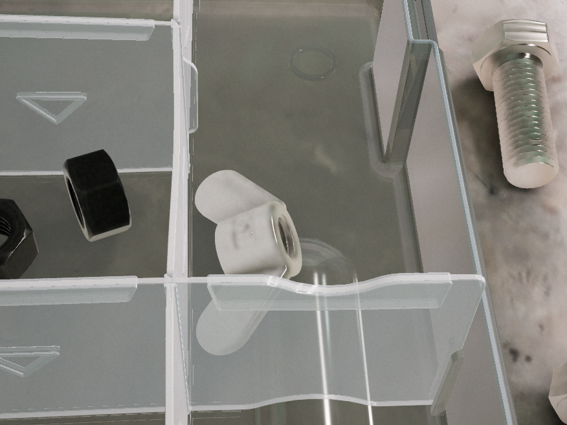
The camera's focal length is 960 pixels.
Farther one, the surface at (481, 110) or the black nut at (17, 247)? the surface at (481, 110)
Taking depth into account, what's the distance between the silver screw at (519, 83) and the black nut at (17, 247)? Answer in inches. 5.8 inches
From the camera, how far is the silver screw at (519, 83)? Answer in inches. 11.0 inches
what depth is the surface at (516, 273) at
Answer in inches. 10.2 inches
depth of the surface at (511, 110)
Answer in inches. 10.8 inches
